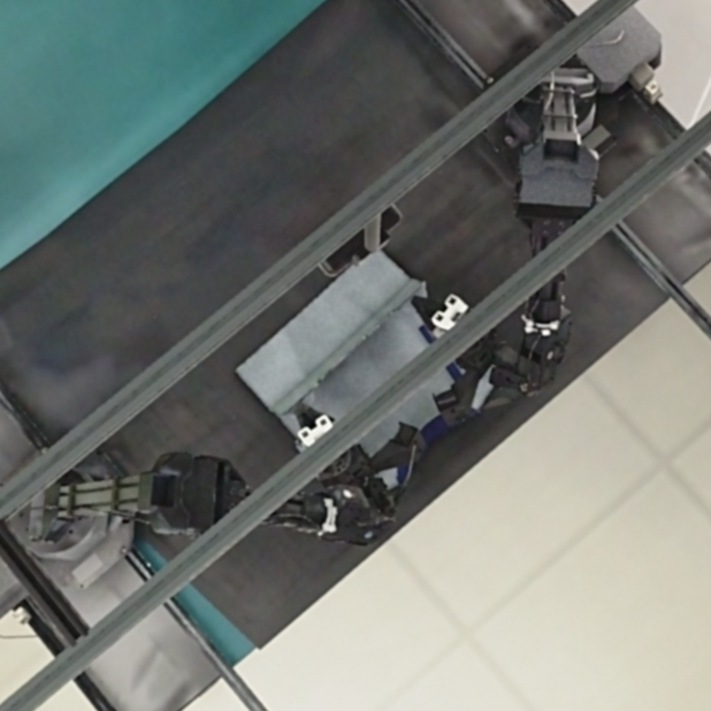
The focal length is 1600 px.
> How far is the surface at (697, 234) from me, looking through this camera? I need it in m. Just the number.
2.39
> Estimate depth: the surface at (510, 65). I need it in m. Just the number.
2.41
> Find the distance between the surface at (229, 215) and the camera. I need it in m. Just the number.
2.43
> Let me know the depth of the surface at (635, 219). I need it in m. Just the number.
2.40
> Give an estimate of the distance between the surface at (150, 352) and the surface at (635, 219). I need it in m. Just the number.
0.76
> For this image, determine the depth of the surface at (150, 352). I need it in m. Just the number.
2.39
